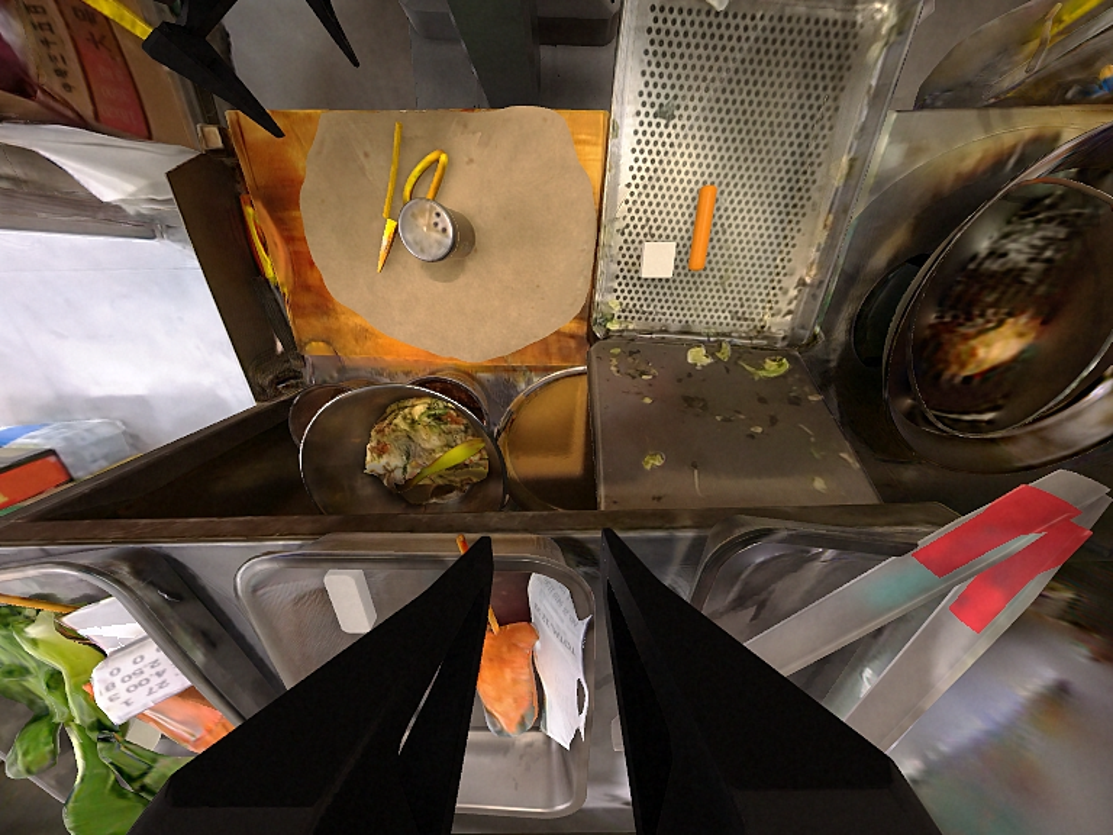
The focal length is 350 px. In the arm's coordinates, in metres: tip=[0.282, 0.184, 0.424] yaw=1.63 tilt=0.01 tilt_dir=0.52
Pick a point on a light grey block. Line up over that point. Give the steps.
Light grey block: pixel (355, 616)
Going straight down, the gripper lands at: (553, 324)
Error right in the picture ≈ -0.141 m
Error up in the picture ≈ -0.146 m
Picture right, in the arm's axes = (cos(yaw), sin(yaw)) = (cos(1.63), sin(1.63)) = (-0.059, 0.998)
Picture up, in the arm's axes = (-sin(yaw), cos(yaw)) = (-0.998, -0.059)
Move = error right × picture right + error up × picture up = -0.141 × (-0.059, 0.998) + (-0.146) × (-0.998, -0.059) = (0.154, -0.132) m
New position = tip + move = (0.282, 0.184) + (0.154, -0.132) = (0.436, 0.052) m
Length of the move = √(0.154² + (-0.132)²) = 0.203 m
Lined up to begin with (within 0.02 m)? 0.203 ≥ 0.02, so no
